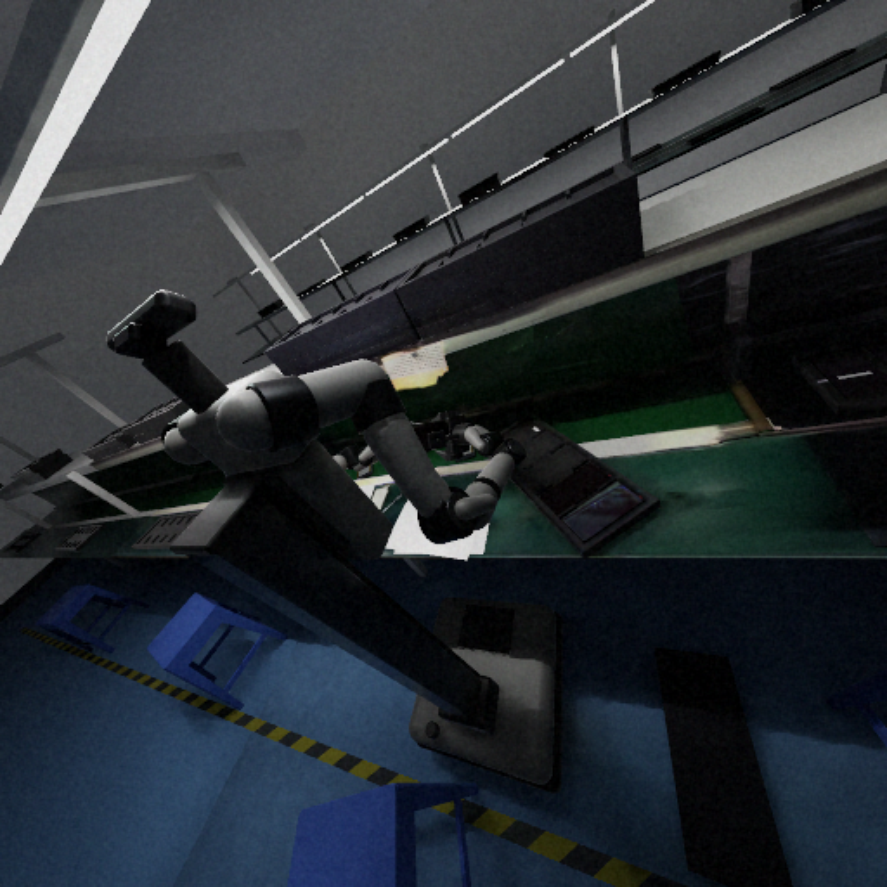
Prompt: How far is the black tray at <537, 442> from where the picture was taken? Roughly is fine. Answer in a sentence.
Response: I'd estimate 100 cm.

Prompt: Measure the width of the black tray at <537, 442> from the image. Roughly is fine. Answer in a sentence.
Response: I'd say 21 cm.

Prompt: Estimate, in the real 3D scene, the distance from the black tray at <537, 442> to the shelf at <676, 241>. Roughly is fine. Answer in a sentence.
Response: It comes to 56 cm.

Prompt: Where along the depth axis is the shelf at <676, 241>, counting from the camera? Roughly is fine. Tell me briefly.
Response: Depth: 60 cm.

